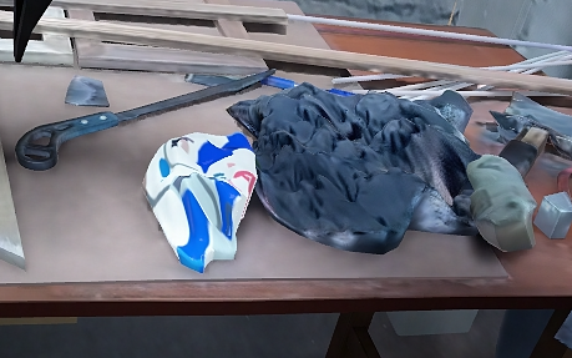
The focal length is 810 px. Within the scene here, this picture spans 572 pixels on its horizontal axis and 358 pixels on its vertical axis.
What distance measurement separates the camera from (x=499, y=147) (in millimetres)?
900

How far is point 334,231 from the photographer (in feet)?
2.121

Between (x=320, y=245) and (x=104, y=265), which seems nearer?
(x=104, y=265)

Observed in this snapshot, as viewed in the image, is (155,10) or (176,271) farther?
(155,10)

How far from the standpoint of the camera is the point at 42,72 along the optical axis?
2.633 feet

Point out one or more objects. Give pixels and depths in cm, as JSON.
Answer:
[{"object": "silvery angular block", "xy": [558, 220], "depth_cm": 73.9}, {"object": "dark grey rag", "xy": [416, 160], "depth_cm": 72.7}]

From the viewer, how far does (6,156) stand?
663mm

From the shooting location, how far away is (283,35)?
1.023m

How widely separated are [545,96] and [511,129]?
0.548 feet

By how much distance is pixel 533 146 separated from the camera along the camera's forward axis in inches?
33.55

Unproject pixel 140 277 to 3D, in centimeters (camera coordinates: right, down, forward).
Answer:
(-10.5, 7.1, 57.2)

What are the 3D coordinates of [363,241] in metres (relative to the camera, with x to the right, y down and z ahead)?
(0.062, 0.050, 0.651)

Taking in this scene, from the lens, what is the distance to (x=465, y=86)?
1.019 m

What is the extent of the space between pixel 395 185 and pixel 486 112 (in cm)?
34.6

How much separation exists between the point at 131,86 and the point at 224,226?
26.9 centimetres

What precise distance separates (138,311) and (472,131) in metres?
0.499

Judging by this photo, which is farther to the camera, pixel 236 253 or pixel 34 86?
pixel 34 86

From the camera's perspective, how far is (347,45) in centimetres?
107.8
